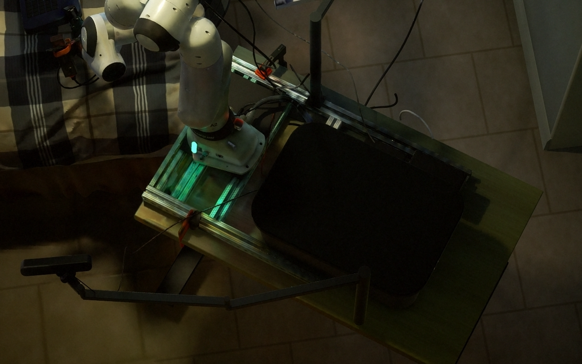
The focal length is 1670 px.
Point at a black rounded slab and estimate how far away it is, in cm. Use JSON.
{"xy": [348, 194], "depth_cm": 448.9}
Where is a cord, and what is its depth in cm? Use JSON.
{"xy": [276, 98], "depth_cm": 470.7}
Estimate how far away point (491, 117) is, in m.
5.58
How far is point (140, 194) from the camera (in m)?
5.48
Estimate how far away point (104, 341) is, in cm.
529.1
